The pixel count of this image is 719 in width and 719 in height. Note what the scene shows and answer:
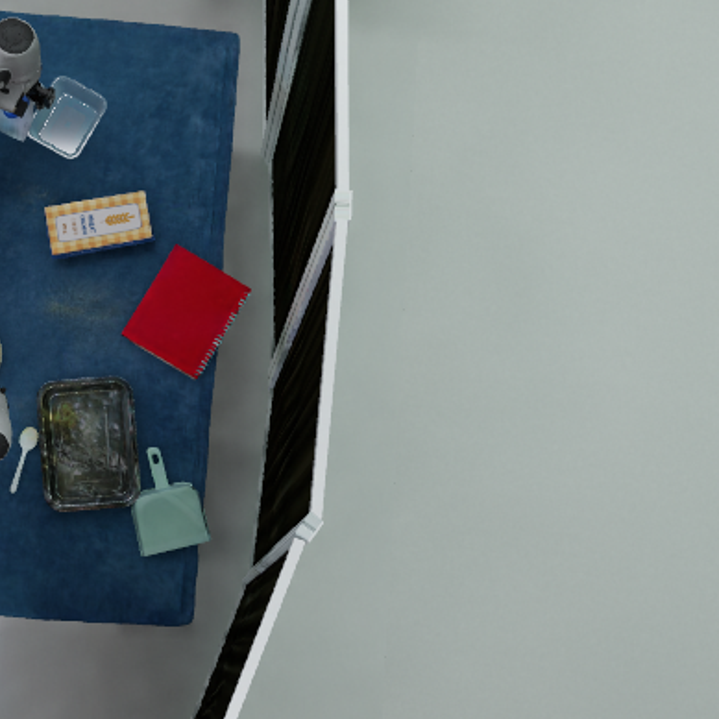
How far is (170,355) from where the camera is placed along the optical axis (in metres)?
3.804

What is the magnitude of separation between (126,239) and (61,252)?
131 millimetres

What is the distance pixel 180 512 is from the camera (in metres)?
3.743

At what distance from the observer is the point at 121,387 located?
3.780m

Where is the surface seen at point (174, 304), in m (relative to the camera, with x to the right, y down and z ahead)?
(-0.369, -0.111, 3.820)

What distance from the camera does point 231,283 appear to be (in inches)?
151.07

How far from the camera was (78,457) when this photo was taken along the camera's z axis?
12.346ft

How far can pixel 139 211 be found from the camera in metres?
3.800

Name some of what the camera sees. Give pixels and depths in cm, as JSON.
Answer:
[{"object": "red spiral notebook", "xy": [204, 300], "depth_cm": 382.7}, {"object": "green dustpan", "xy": [176, 524], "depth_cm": 374.1}, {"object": "metal tray", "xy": [98, 470], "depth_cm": 376.3}]

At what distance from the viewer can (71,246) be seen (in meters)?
3.776

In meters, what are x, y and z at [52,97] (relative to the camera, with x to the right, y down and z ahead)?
(-0.588, -0.504, 3.660)

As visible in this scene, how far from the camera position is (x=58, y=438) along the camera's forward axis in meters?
3.765
